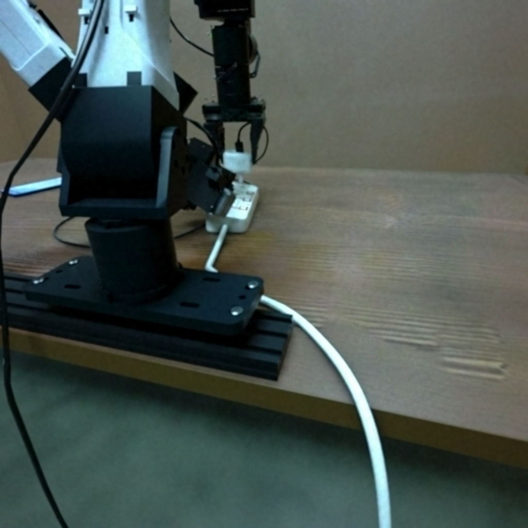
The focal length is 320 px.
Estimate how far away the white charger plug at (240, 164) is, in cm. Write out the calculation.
Real size ≈ 5.7 cm
Opposite edges: (227, 150), (249, 173)
Size in the image = √((249 − 227)² + (173 − 150)²) = 32 px
Depth = focal length × real size / size in the image = 320 × 5.7 / 32 = 57.0 cm
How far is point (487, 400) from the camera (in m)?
0.222
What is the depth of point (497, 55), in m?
0.729
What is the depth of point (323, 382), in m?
0.239
